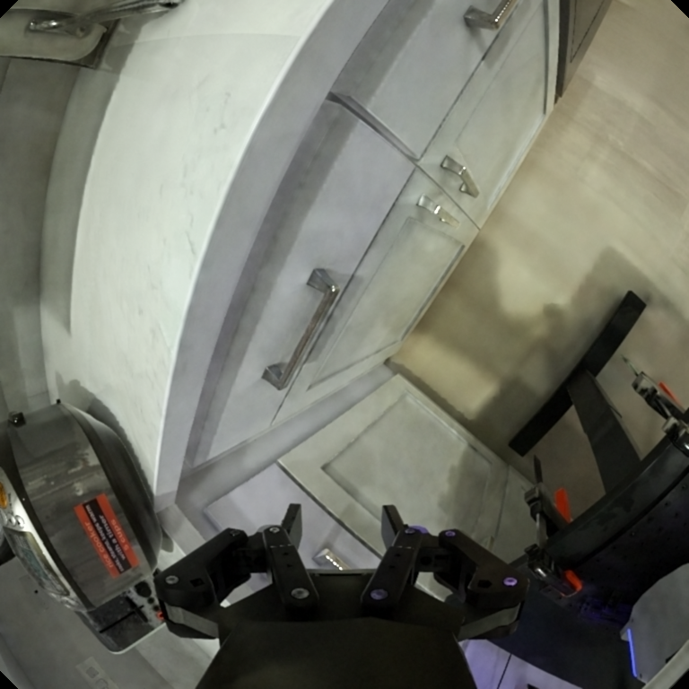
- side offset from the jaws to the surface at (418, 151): right by 3 inches
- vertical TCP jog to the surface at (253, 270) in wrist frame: up by 7 inches
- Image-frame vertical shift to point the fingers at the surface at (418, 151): up
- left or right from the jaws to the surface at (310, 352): left
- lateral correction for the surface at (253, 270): left
